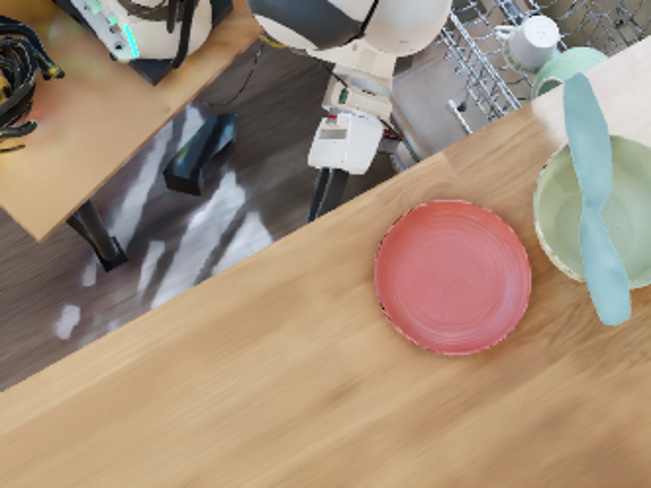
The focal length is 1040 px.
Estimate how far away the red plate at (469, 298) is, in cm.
130.0
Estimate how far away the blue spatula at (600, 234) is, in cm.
129.0
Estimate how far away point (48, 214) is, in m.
1.434
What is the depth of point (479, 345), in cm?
126.8
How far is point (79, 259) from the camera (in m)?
2.195
